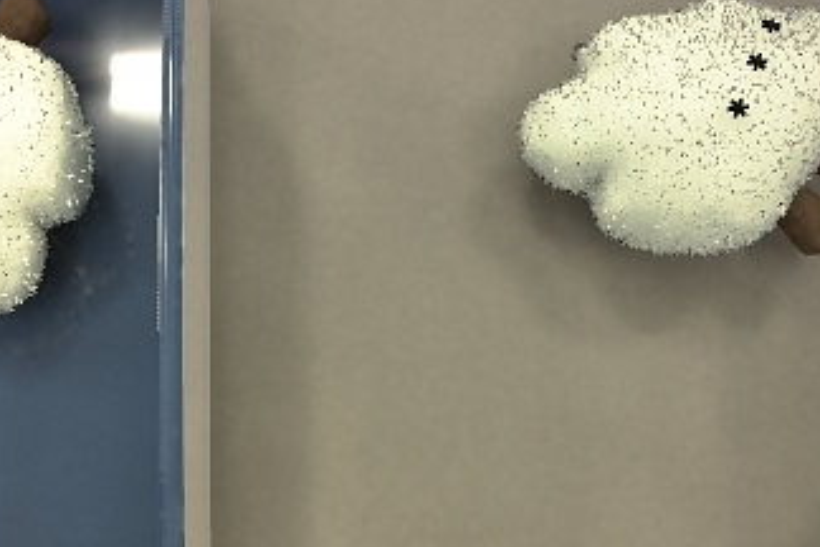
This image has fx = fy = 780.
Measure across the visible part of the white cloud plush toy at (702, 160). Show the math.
True size ≈ 8.2 cm
Edges: (699, 0), (704, 258)
Apparent size = sqrt((704 - 699)^2 + (258 - 0)^2) = 258 px
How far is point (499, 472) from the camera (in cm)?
24.0
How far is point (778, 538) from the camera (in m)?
0.237
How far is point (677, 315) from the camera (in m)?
0.255
